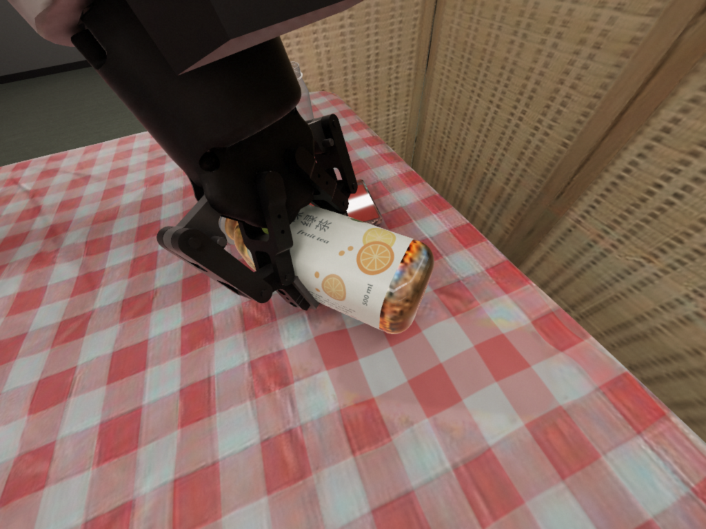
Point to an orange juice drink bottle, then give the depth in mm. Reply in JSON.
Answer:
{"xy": [346, 269], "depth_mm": 148}

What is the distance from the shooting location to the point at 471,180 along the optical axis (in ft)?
2.055

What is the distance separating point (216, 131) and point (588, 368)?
295mm

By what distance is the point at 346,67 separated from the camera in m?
0.579

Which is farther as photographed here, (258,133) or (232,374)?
(232,374)

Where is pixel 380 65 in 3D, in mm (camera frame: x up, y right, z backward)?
(503, 69, -607)

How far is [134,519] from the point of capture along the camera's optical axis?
16.1 centimetres

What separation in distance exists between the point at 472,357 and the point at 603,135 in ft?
1.304

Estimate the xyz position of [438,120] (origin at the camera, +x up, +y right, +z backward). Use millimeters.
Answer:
(407, 242, -676)

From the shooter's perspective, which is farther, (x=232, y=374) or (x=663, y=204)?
(x=663, y=204)

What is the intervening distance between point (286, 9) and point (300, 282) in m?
0.133

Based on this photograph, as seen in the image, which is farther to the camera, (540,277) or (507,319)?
(540,277)

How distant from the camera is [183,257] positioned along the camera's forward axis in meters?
0.118

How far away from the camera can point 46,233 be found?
335mm

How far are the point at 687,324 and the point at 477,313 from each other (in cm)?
37.6

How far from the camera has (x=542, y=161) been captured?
1.448 ft

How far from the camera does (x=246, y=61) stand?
90 millimetres

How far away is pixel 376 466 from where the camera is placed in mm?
167
